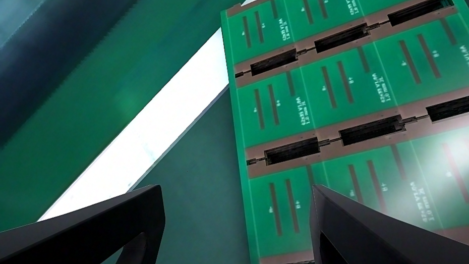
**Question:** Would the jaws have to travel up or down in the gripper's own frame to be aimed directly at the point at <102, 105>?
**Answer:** Down

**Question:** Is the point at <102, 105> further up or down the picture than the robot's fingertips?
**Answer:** Up

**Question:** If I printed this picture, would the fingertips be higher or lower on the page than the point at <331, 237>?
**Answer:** Higher

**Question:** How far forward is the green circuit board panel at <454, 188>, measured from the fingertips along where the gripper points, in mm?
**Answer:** 17 mm

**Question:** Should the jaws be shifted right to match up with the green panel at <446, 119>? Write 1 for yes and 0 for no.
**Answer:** 1

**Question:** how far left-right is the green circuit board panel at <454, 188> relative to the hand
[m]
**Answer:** Right 0.08 m

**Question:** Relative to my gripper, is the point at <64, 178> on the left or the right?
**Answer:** Left

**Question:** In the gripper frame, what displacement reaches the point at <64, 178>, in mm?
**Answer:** Left 148 mm, down 68 mm, forward 130 mm

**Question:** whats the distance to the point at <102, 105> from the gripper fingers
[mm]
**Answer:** 207 mm

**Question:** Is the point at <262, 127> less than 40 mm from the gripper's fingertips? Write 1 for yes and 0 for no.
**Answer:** 0

